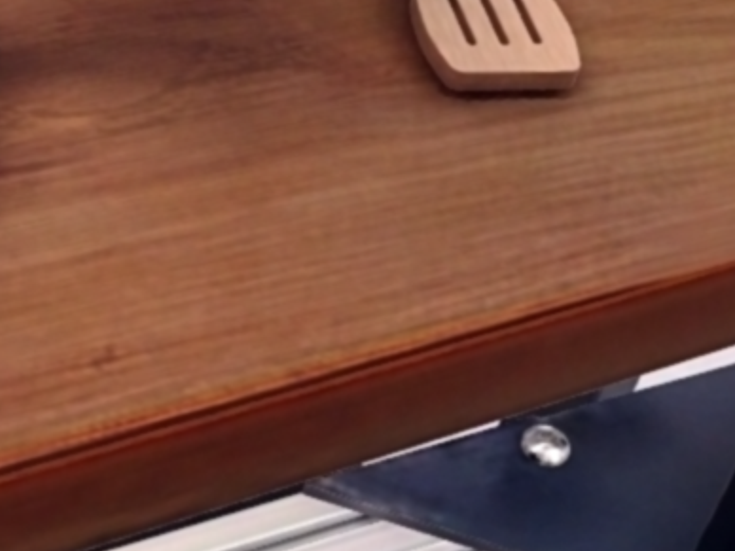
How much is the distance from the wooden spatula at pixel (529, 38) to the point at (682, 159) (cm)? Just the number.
5
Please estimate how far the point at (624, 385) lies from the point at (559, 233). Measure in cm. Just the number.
55
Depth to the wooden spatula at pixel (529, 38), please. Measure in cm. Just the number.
66
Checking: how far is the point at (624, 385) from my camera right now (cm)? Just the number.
116
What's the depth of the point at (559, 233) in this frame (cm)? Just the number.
62
